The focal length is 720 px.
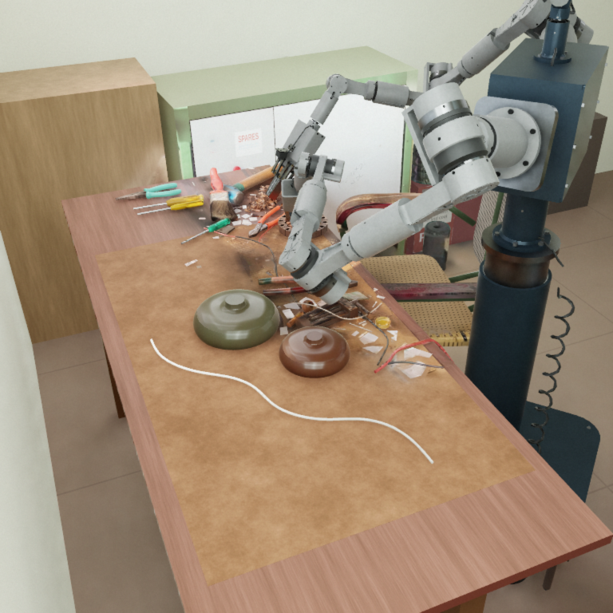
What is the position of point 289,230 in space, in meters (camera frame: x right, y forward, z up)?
(-0.043, 1.808, 0.191)

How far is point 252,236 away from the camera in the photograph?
1822mm

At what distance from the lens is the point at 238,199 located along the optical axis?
6.435 feet

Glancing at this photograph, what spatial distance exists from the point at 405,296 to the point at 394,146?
1.185 m

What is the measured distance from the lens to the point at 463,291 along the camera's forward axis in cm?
180.6

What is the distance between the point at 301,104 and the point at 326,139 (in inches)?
7.03

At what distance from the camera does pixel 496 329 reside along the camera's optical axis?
158.6cm

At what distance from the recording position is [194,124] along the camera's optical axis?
2437mm

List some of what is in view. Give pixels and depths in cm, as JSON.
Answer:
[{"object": "brown round cover", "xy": [321, 347], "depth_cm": 137.9}, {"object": "green round cover", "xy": [223, 326], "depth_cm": 143.1}, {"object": "red handled paint brush", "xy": [218, 200], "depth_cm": 191.5}]

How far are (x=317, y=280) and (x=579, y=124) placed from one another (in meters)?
0.535

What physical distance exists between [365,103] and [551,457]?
1456 millimetres

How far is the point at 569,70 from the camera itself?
1264mm

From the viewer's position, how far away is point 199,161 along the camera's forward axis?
2514 mm

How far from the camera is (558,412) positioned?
202.7cm

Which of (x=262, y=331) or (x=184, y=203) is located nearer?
(x=262, y=331)

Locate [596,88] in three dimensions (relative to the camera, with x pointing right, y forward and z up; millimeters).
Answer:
(553, 1377, 415)

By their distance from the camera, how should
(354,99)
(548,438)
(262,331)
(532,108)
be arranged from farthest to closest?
(354,99)
(548,438)
(262,331)
(532,108)

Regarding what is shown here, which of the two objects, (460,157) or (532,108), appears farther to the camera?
(532,108)
